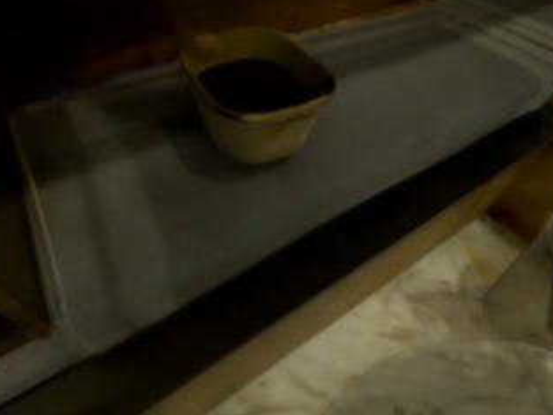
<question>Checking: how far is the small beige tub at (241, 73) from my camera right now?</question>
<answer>210 mm</answer>
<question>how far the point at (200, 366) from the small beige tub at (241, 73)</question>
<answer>176 mm</answer>
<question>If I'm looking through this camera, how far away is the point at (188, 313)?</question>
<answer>200 mm</answer>
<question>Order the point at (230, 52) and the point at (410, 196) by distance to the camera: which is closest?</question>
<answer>the point at (230, 52)</answer>
